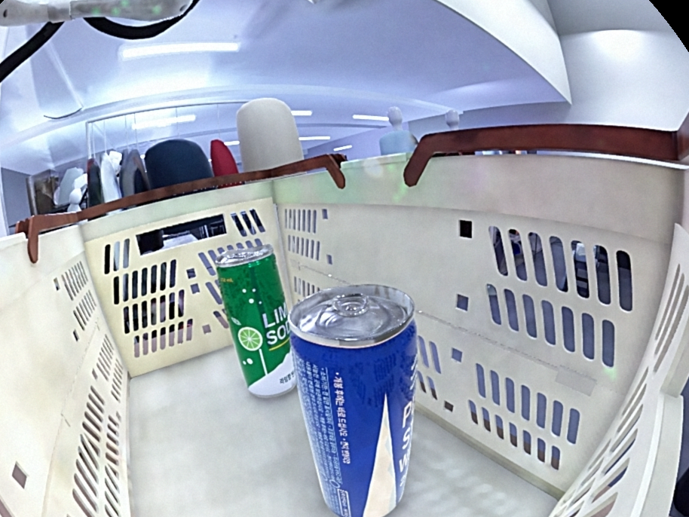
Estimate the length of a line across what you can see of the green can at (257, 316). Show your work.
Actual size ~ 13.5 cm
Opposite edges: (242, 248), (275, 397)
Size in pixels = sqrt((275 - 242)**2 + (397 - 248)**2) = 153 px
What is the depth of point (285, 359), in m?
0.25
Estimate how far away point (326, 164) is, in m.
0.23
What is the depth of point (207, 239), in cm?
31.2
